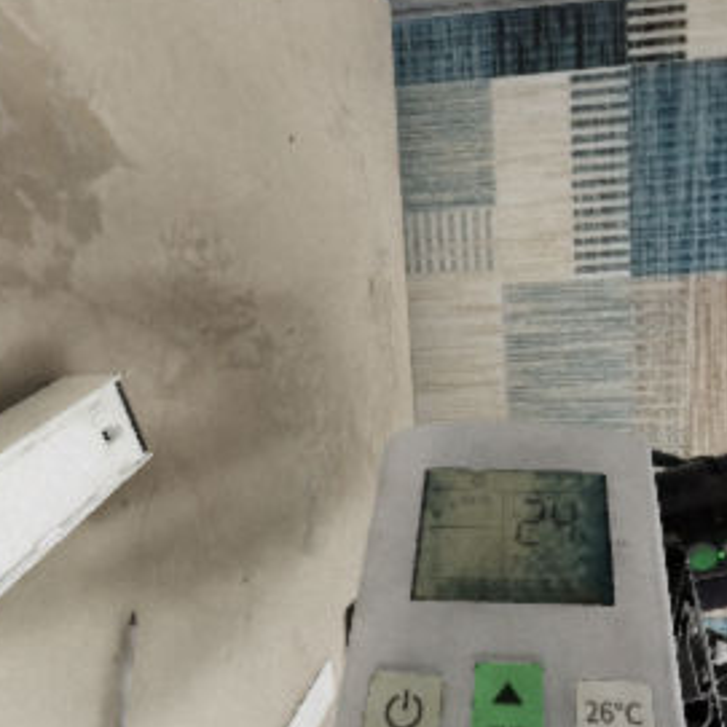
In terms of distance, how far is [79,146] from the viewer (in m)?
0.237

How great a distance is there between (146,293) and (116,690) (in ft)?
0.466

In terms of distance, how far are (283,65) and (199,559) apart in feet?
0.933

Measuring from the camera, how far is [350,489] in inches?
17.99

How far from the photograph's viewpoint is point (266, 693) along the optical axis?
1.028 ft

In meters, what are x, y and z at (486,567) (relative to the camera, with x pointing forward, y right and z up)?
(0.101, 0.022, -0.036)

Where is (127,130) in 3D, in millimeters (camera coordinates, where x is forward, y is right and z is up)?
(262, -77, 78)

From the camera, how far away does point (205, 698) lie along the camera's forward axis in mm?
264

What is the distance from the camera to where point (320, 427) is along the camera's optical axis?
412 millimetres

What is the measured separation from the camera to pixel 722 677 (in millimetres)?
272

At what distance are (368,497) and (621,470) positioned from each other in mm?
403

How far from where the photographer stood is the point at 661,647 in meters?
0.084

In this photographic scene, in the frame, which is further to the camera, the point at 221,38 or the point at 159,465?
the point at 221,38

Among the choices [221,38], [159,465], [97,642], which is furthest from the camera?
[221,38]

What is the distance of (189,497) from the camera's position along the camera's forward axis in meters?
0.270

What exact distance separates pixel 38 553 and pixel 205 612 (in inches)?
4.69

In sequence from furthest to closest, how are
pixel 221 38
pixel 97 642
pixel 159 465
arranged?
1. pixel 221 38
2. pixel 159 465
3. pixel 97 642

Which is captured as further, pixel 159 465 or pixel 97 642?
pixel 159 465

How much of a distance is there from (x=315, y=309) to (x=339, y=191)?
11.0 cm

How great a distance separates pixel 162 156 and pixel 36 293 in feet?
0.303

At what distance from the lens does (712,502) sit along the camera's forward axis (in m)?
0.243

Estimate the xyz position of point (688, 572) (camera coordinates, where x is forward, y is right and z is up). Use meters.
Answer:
(0.169, 0.103, -0.067)
